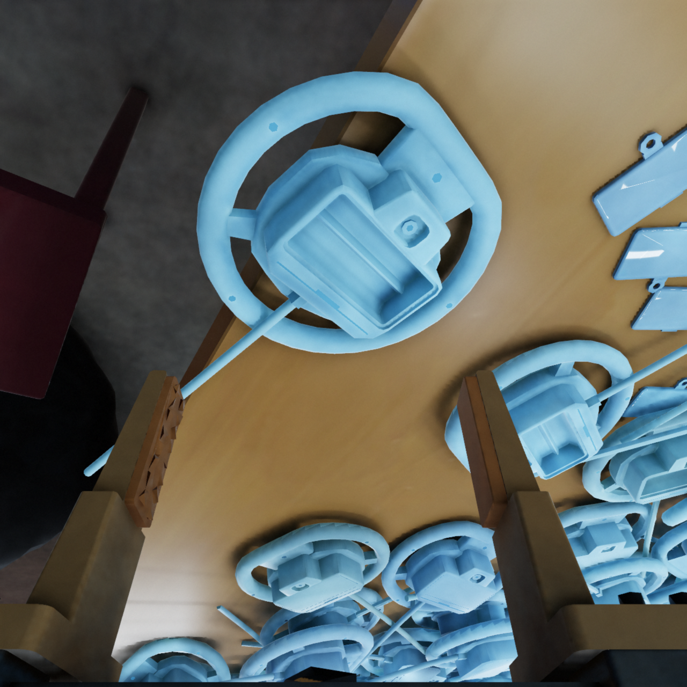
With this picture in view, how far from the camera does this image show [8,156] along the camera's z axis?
848 mm

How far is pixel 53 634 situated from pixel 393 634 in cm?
43.9

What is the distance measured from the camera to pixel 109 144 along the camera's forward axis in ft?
2.062

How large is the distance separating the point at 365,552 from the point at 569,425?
17.2 centimetres

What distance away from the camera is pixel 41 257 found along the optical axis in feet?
1.673

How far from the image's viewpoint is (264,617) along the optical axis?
0.414 m

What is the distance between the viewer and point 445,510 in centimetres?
34.0

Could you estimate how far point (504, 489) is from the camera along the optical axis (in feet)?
0.338

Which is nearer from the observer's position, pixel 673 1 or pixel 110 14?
pixel 673 1

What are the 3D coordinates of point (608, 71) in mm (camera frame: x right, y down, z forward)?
(84, -87, 159)

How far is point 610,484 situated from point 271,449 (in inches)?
8.92

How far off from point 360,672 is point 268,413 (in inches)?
16.88

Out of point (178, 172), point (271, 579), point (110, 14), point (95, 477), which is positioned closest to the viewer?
point (271, 579)

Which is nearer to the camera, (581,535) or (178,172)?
(581,535)

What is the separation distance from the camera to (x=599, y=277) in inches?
8.59

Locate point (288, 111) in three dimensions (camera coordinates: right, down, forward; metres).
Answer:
(-0.015, -0.064, 0.138)

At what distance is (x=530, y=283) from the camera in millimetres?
214
